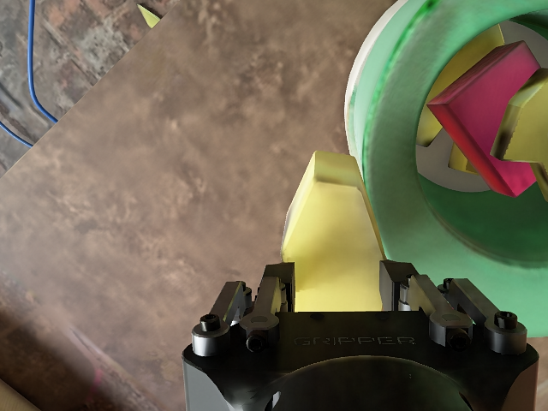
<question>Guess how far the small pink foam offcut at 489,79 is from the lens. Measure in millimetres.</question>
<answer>301mm</answer>
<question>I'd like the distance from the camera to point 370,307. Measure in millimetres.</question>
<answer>216mm</answer>
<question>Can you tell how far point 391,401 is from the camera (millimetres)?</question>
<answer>75mm</answer>
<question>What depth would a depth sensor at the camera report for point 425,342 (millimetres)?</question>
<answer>119mm</answer>
